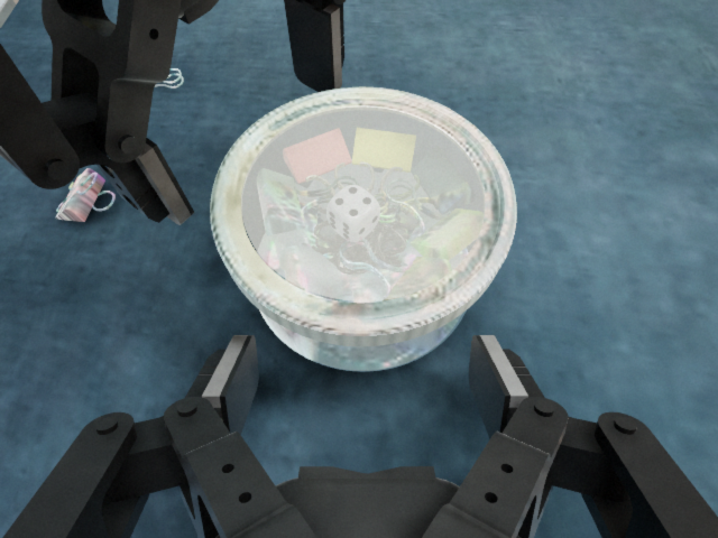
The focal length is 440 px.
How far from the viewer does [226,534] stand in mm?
79

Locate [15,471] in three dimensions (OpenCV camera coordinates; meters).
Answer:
(-0.126, 0.074, 0.161)

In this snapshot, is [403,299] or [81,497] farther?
[403,299]

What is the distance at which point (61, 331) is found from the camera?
0.187 m

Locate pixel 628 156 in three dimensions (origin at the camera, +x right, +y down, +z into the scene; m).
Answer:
(0.143, -0.060, 0.234)

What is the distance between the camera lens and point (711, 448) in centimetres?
16.5

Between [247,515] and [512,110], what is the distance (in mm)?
242

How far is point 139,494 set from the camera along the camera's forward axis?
115 millimetres

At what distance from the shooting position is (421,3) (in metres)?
0.300

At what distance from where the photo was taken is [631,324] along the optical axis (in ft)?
0.620

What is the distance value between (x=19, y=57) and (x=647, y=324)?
0.377 meters

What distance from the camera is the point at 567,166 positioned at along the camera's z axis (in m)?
0.231

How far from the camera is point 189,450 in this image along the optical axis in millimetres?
104

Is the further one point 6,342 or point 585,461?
point 6,342

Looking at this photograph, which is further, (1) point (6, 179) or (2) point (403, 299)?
(1) point (6, 179)

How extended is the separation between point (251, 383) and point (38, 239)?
13.8 centimetres

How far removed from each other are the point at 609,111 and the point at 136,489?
11.13 inches
